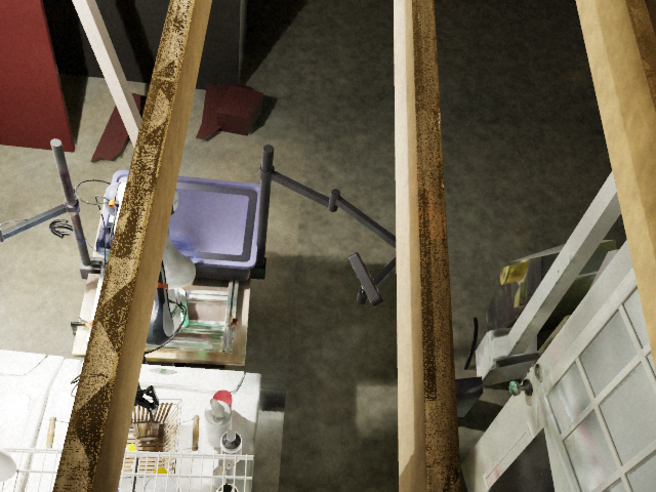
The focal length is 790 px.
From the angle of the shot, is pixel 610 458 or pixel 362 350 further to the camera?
pixel 362 350

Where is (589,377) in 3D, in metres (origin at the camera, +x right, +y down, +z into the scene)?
(0.749, 0.377, 2.245)

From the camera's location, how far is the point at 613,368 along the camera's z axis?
211.8 cm

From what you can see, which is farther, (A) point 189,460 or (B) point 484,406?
(B) point 484,406

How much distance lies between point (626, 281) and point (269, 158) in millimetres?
1182

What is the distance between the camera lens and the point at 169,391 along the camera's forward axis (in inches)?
106.96

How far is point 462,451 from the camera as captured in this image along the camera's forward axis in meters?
3.633

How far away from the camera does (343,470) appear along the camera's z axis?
3.520 metres

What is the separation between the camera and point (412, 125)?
1.245 meters

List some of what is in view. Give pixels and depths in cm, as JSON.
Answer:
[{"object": "white machine", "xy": [218, 380], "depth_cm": 276.3}, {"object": "slatted basket", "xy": [134, 441], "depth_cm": 256.2}]

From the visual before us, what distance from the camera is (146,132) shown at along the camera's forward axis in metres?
1.144

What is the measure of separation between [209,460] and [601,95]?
1.689 meters

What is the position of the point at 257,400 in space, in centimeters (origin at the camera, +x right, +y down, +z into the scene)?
(-23.8, 52.4, 270.1)

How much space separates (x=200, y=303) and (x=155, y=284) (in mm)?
1877

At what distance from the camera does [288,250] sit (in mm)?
4155

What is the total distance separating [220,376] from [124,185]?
794 mm

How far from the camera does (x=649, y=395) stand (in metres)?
1.967

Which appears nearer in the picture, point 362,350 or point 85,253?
point 85,253
